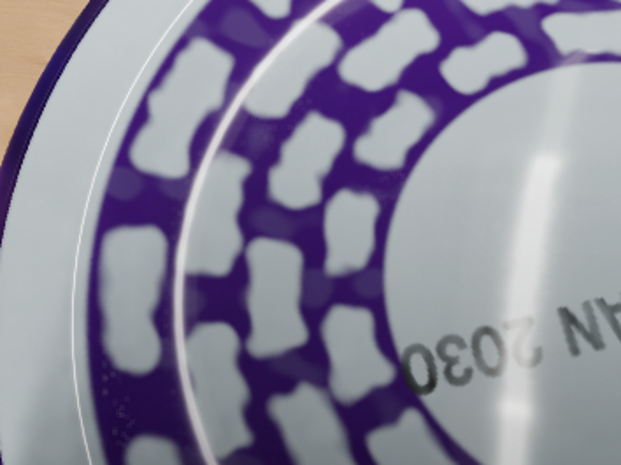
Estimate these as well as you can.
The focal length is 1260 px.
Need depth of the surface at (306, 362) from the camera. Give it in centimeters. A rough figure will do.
Its depth is about 6 centimeters.

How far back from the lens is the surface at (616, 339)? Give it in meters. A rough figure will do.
0.06 meters from the camera.

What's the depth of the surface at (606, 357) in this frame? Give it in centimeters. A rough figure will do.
The surface at (606, 357) sits about 6 centimeters away.

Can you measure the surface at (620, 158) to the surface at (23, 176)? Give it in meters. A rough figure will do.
Around 0.03 meters, point to point.

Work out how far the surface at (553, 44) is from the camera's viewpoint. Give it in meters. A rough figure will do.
0.07 meters from the camera.

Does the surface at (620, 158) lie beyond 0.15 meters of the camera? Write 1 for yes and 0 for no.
0

